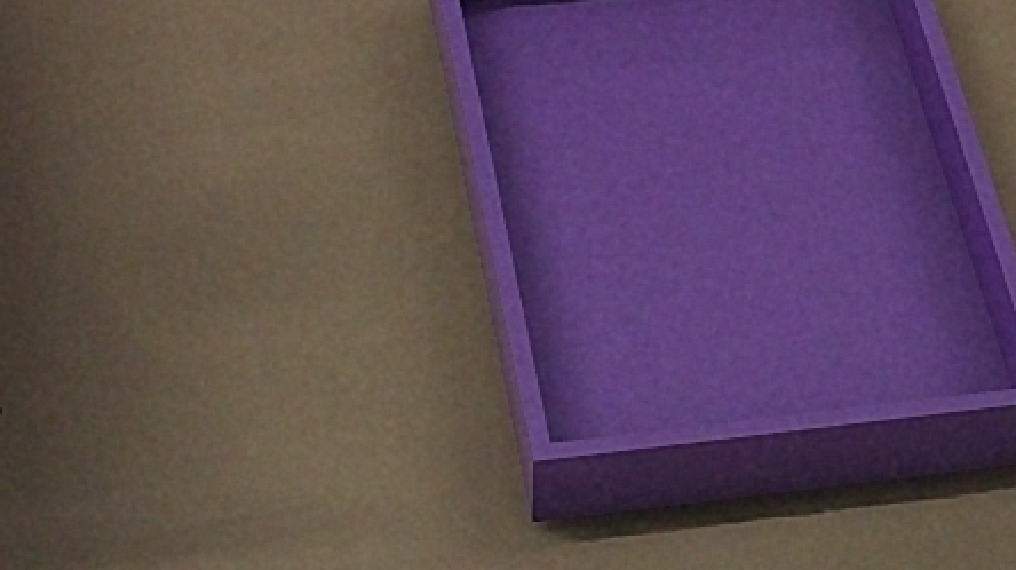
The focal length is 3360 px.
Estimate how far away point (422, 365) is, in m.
1.377
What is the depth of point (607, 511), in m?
1.332
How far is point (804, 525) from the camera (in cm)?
133.6
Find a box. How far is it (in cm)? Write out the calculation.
Position in the image: (840, 230)
Edges: (478, 249), (981, 150)
Size in the image = √((981 - 478)² + (249 - 150)²) = 513 px
Physical size ≈ 21.8 cm
Depth = focal length · physical size / size in the image = 3360 · 21.8 / 513 = 142.8 cm
